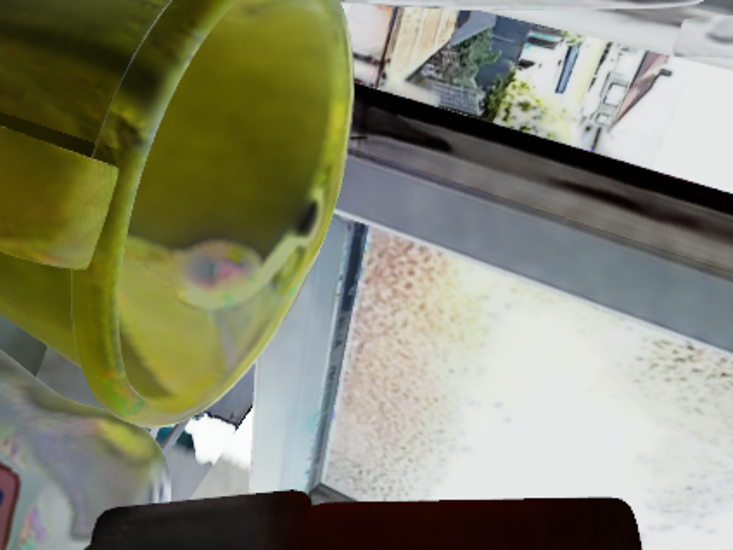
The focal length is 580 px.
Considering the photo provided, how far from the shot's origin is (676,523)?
445mm

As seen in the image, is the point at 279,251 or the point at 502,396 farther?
the point at 502,396

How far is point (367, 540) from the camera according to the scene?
0.079 meters

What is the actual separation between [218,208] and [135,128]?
141 millimetres

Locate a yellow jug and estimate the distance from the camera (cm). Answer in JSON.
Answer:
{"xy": [187, 116], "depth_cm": 24.7}

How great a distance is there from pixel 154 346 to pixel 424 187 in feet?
0.572

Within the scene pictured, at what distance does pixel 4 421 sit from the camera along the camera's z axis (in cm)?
16.3

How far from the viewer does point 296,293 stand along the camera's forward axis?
251 millimetres

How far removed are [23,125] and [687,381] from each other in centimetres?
38.7

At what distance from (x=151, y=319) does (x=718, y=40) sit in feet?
0.704

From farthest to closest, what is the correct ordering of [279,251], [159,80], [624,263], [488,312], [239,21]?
[488,312], [624,263], [279,251], [239,21], [159,80]

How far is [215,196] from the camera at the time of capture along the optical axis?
0.255m

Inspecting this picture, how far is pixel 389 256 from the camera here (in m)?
0.415

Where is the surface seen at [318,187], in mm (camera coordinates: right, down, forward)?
(-21, -37, 250)

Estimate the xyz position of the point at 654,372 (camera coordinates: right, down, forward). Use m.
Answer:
(0.182, 0.062, 0.385)

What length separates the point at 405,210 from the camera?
0.337 m

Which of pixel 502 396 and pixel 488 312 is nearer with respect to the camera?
pixel 488 312

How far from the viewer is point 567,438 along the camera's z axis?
0.442 m
